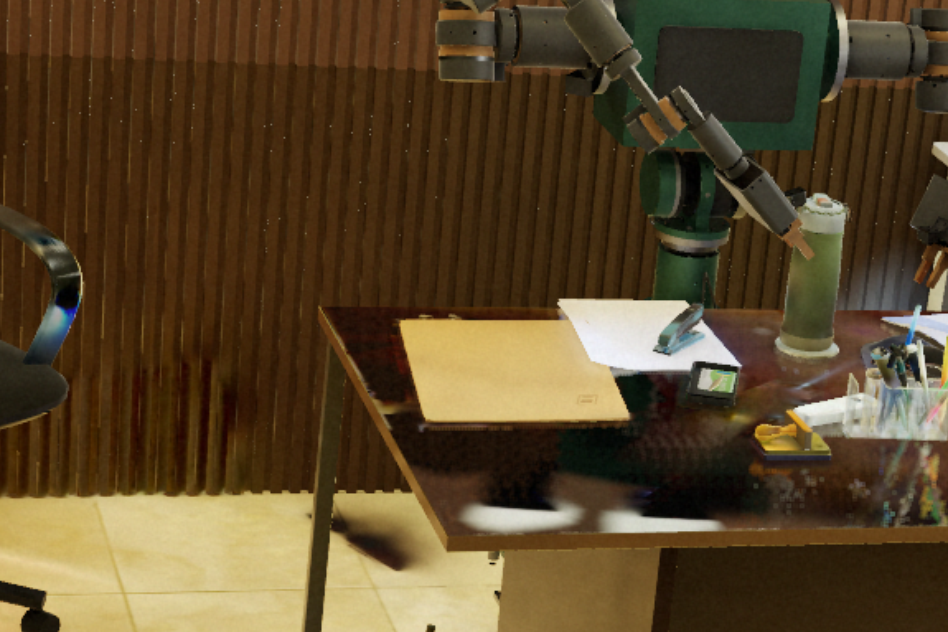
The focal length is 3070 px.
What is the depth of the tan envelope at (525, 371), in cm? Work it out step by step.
True size ≈ 29.8 cm
Edges: (412, 371), (611, 371)
Apparent size = 611 - 412 = 199 px
Distance = focal length * true size / apparent size = 3070 * 29.8 / 199 = 459.7 cm
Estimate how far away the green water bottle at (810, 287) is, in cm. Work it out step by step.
True size ≈ 18.9 cm
Edges: (805, 351), (816, 232)
Apparent size = sqrt((816 - 805)^2 + (351 - 232)^2) = 120 px
Distance = focal length * true size / apparent size = 3070 * 18.9 / 120 = 483.5 cm
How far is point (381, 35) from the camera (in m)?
5.618
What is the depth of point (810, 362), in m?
4.748
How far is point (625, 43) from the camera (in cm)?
436.5
